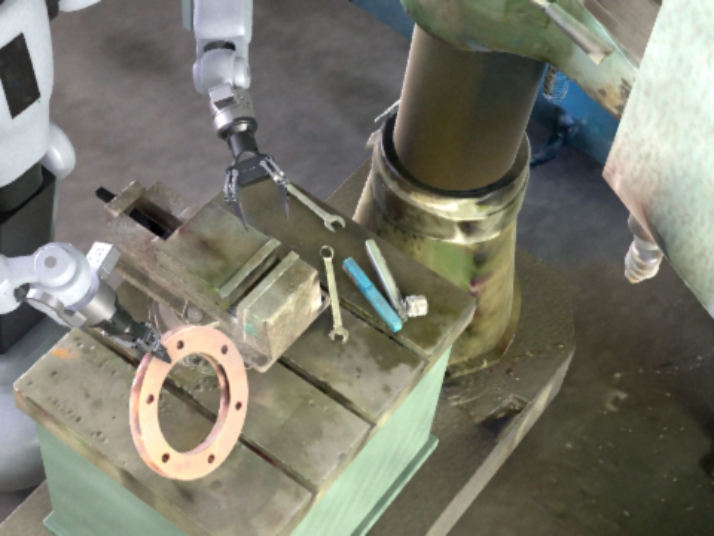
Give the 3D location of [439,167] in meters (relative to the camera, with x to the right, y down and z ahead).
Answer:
(0.168, -0.205, 2.841)

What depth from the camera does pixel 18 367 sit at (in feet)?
10.165

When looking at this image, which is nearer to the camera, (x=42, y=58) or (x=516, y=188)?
(x=42, y=58)

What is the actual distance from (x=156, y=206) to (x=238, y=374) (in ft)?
1.290

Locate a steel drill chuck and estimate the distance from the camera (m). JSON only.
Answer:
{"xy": [640, 264], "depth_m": 2.298}

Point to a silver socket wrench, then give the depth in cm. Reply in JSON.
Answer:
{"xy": [396, 304], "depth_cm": 268.0}

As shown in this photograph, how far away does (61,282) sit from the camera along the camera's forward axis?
6.810 ft

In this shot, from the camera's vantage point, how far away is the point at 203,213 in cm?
260.2

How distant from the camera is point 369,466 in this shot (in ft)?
9.233

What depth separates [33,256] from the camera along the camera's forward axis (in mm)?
2085

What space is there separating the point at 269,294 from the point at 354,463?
1.343 feet

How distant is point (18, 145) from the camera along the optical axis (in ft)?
8.218

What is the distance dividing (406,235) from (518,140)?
322 mm

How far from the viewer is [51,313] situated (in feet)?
6.901

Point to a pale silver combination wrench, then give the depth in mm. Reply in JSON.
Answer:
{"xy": [333, 297], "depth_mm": 2695}

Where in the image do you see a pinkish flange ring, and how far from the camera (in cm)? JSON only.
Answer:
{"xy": [146, 395], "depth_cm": 230.6}

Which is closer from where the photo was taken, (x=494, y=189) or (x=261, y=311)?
(x=261, y=311)

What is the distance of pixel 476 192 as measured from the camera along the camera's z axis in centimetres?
289.8

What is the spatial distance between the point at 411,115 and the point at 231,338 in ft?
1.996

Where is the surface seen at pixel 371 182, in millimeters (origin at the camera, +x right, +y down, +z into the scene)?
(31, -187, 3055)

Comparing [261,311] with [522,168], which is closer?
[261,311]
